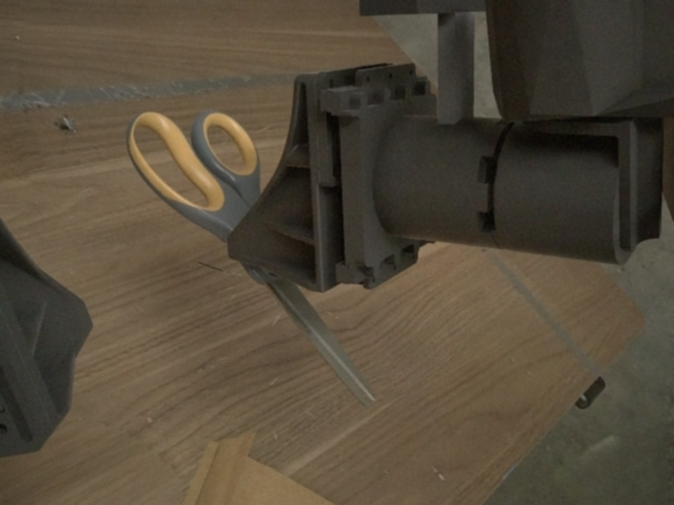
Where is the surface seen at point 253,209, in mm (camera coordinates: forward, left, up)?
(386, 43, 22)

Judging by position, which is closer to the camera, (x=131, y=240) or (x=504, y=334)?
(x=131, y=240)

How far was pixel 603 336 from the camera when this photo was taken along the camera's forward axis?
2.954 ft

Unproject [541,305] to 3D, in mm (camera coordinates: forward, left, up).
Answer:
(864, -235, -61)

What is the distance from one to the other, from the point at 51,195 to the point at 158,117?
0.601 ft

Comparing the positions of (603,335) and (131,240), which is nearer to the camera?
(131,240)

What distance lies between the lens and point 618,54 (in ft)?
0.840

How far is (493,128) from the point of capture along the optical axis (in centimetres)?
31.1

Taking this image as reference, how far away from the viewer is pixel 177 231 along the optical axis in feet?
1.998

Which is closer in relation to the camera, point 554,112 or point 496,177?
point 554,112

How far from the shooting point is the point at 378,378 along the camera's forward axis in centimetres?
63.0

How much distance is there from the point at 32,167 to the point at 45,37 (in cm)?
17.3

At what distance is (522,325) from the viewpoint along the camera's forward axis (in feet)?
2.666

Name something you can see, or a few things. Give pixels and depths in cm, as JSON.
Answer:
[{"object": "scissors", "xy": [233, 196], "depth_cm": 42.2}]

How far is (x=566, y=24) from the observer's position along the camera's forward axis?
0.818ft

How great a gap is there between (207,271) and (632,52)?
0.406 metres

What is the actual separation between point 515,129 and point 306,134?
9.7 cm

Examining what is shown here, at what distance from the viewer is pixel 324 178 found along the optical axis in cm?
33.4
